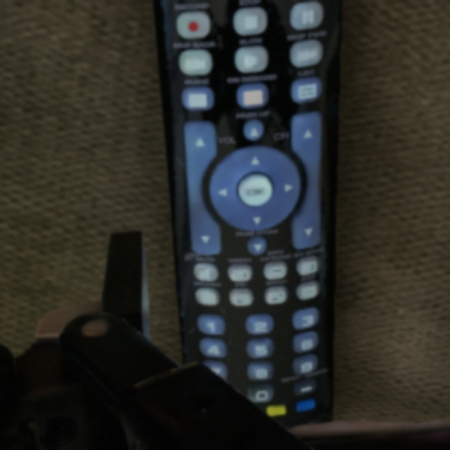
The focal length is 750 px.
Which way is pixel <189, 305> from the gripper, left or right? Answer: left
On which side, left or right, of the fingers is pixel <380, 130>? Answer: right
Compute the distance from the fingertips to pixel <40, 83>. [centimeters] Digits only. Answer: 10
